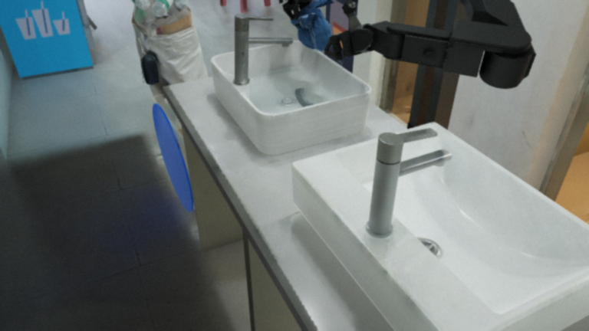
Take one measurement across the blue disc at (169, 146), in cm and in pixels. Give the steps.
Real size ≈ 53.2 cm
Edge pixels: (155, 103), (191, 212)
Size in pixels = √((191 - 155)² + (212 - 103)²) = 115 px
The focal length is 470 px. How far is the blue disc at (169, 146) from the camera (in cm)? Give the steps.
Distance from the camera = focal length × real size / size in pixels = 470 × 53.2 / 115 = 217.4 cm
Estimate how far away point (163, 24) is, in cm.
226.7
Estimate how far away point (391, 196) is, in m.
0.808
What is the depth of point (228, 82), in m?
1.439
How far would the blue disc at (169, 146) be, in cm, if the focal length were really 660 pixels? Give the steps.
Distance from the camera = focal length × real size / size in pixels = 660 × 53.2 / 115 = 305.3 cm
